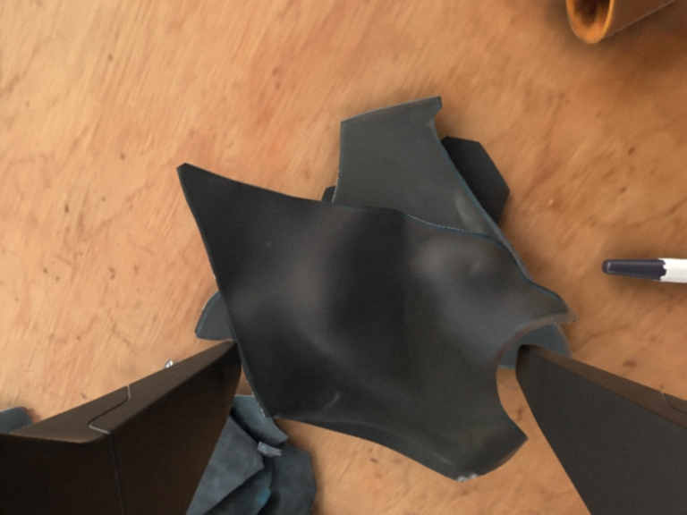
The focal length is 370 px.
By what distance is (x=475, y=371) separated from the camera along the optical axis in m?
0.11

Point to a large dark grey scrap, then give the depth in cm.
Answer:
(419,358), 11.2 cm

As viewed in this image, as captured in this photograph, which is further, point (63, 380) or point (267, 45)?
point (63, 380)

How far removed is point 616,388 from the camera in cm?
7.4

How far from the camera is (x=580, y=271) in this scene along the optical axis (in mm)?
134

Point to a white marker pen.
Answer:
(675, 270)

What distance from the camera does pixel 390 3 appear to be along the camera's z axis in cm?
12.3

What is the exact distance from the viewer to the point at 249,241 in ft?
0.33

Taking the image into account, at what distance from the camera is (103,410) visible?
0.205 ft

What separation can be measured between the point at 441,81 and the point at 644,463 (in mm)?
116

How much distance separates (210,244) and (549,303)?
91mm

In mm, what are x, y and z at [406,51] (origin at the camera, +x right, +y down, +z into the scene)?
(22, -70, 126)

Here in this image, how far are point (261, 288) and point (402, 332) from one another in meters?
0.04

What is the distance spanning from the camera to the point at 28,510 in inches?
1.70

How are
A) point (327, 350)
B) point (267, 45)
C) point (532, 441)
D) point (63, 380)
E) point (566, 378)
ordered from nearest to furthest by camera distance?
point (566, 378) → point (327, 350) → point (267, 45) → point (532, 441) → point (63, 380)

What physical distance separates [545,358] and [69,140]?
0.627ft

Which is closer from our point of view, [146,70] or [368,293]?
[368,293]

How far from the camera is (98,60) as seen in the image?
143 mm

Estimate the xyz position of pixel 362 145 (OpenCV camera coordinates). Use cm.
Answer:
(0.7, -3.9, 12.9)
